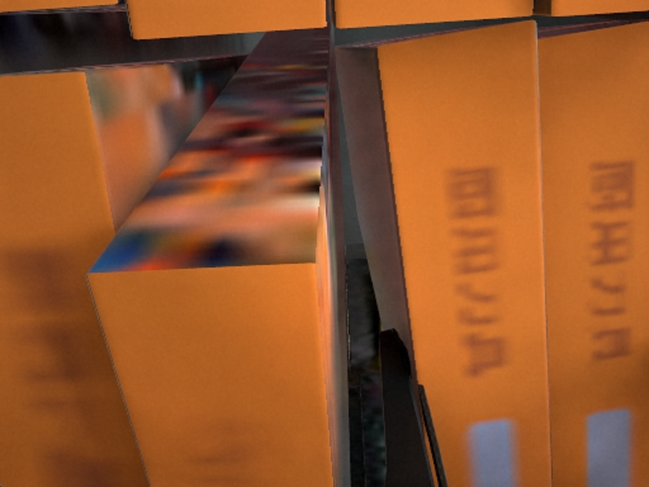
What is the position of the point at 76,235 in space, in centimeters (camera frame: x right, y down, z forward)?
(-3.6, -0.1, 8.0)

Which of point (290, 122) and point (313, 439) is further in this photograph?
point (290, 122)

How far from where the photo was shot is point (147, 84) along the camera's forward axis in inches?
3.70

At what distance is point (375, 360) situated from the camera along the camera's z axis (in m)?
0.422

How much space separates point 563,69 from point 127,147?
78 mm

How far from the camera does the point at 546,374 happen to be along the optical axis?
0.392ft

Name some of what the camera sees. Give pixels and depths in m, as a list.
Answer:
- boxed knife [238,403]: 0.076 m

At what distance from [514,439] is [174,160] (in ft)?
0.310

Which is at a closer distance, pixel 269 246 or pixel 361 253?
pixel 269 246

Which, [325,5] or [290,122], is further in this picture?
[290,122]

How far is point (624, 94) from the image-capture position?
10.3cm

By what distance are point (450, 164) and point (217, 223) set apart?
49 mm

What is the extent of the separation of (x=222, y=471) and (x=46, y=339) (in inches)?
1.33

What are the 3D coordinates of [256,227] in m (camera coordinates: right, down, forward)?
(-0.009, -0.002, 0.075)

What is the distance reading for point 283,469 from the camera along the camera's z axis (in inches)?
3.24

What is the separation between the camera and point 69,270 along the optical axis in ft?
0.267

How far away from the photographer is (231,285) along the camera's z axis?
0.068 metres

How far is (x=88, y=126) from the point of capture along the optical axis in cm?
7.5
